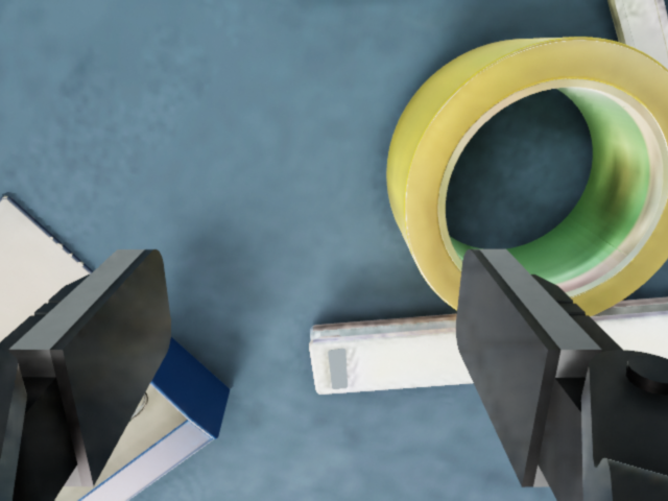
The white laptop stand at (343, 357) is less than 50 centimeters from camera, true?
Yes
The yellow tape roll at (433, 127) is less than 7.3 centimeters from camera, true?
No
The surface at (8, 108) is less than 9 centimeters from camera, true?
No
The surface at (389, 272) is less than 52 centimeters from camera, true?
Yes
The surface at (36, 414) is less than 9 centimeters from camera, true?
Yes
